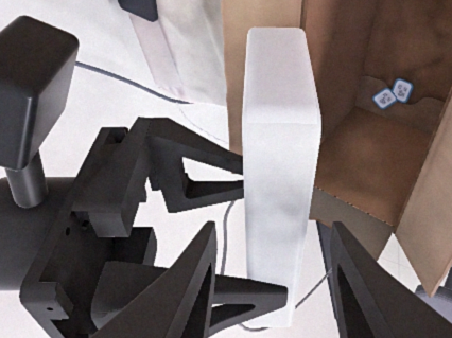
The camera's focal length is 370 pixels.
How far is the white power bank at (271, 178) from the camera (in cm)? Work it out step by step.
True size ≈ 2.3 cm
Edge pixels: (244, 178), (314, 178)
Size in the image = 314 - 244 = 70 px
Depth = focal length * true size / size in the image = 370 * 2.3 / 70 = 12.2 cm
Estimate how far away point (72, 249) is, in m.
0.166
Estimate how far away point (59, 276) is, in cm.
15.6
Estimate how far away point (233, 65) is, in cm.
26.3
